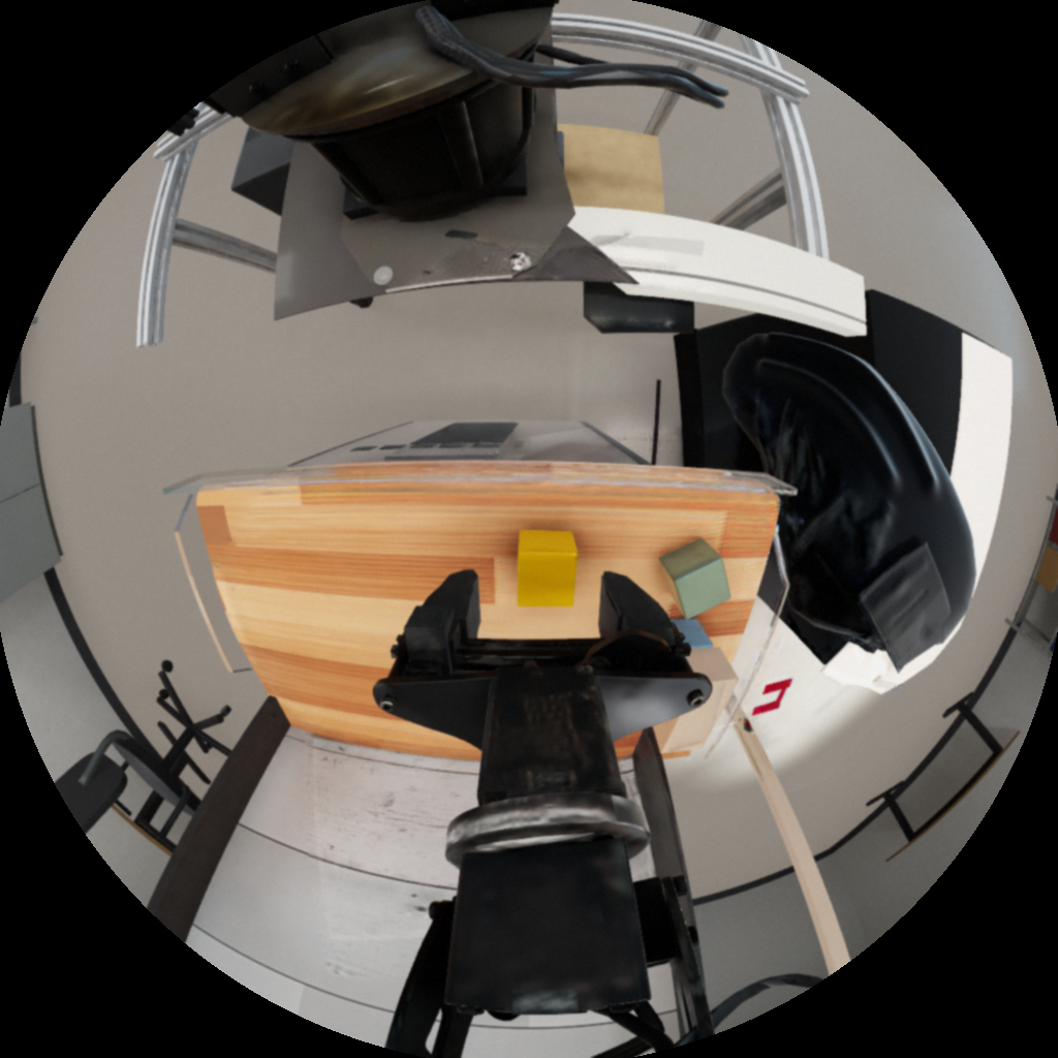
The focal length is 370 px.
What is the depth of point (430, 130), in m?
0.064
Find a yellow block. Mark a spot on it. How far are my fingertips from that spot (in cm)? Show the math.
Where the fingertips would meet: pixel (539, 595), depth ≈ 15.8 cm
Yellow block: pixel (555, 582), depth ≈ 17.8 cm
Ahead = object depth - fingertip depth = 17.8 - 15.8 = 2.0 cm
Right of the fingertips ≈ 0.8 cm
Down from the fingertips ≈ -0.3 cm
Total distance = √(ahead² + right² + down²) = √(2.0² + 0.8² + (-0.3)²) = 2.2 cm
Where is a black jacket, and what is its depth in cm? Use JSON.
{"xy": [845, 441], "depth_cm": 22.2}
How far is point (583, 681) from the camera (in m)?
0.090
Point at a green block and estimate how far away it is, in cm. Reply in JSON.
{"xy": [706, 577], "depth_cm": 17.6}
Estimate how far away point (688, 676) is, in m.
0.095
